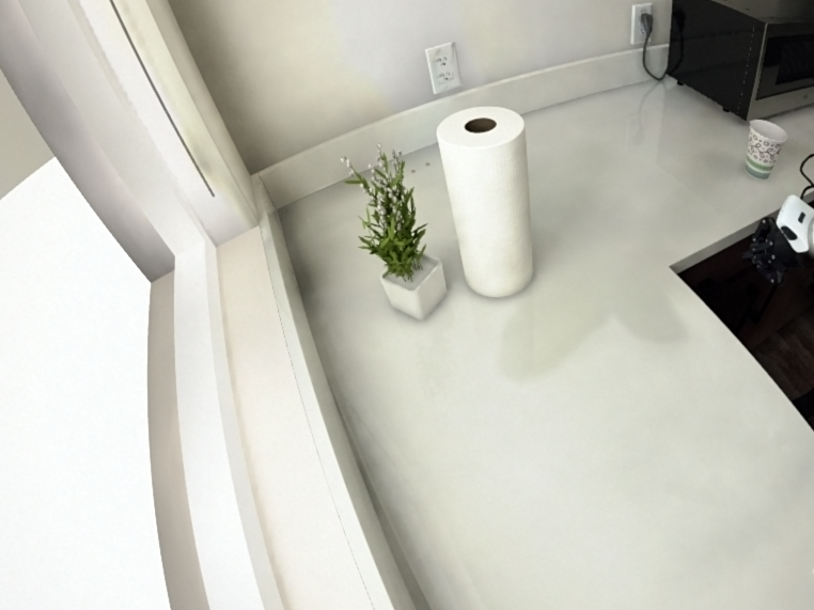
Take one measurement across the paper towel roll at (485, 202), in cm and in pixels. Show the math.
Physical size ≈ 11.1 cm
Edges: (451, 209), (529, 194)
Apparent size = √((529 - 451)² + (209 - 194)²) = 79 px
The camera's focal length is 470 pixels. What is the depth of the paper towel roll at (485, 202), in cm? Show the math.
Depth = focal length · physical size / apparent size = 470 · 11.1 / 79 = 66.0 cm
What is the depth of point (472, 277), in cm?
73.2
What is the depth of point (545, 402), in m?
0.626
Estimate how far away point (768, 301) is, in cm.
105.4
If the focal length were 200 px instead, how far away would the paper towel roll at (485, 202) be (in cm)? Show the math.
Depth = focal length · physical size / apparent size = 200 · 11.1 / 79 = 28.1 cm
